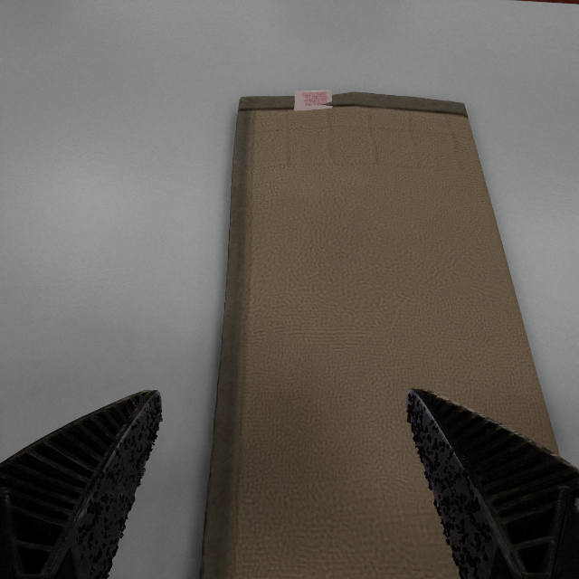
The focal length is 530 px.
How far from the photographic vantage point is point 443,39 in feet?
1.457

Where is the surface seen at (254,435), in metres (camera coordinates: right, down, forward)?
(-0.017, 0.070, 0.253)

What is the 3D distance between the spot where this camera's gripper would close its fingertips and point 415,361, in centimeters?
11.7

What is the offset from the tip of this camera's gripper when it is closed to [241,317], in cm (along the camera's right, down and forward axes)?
(-2.5, -1.2, 11.3)

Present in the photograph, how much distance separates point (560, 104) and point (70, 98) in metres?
0.372

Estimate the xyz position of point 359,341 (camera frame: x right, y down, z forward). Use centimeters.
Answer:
(3.7, 2.7, 27.9)

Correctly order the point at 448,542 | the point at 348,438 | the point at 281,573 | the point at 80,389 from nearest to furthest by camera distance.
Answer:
the point at 448,542
the point at 281,573
the point at 348,438
the point at 80,389

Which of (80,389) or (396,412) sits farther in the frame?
(80,389)

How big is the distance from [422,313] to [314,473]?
106mm

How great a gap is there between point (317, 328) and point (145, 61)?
0.928ft

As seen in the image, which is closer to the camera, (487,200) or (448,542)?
(448,542)

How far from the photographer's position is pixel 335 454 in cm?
24.5

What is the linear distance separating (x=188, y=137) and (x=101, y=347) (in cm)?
17.1

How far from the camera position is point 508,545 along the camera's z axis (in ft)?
0.344

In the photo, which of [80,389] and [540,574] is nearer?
[540,574]

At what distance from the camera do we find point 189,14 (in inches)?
18.24

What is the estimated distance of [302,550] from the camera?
22.3 cm

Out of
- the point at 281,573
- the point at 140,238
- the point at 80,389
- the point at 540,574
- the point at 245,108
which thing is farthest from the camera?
the point at 245,108

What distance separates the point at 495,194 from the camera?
35.0cm

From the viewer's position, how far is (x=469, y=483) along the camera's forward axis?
120mm

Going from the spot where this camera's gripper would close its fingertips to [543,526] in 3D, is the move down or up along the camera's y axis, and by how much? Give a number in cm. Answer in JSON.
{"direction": "down", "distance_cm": 2.4}

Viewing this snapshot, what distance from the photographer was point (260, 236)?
31.8 cm

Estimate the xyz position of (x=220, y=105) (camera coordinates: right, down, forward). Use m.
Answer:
(-0.052, -0.139, 0.399)

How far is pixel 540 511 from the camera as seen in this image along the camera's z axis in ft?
0.369

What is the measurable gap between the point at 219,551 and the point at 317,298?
135 mm

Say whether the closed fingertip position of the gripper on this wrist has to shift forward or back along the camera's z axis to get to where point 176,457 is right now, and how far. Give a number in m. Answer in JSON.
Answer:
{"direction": "forward", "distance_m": 0.081}
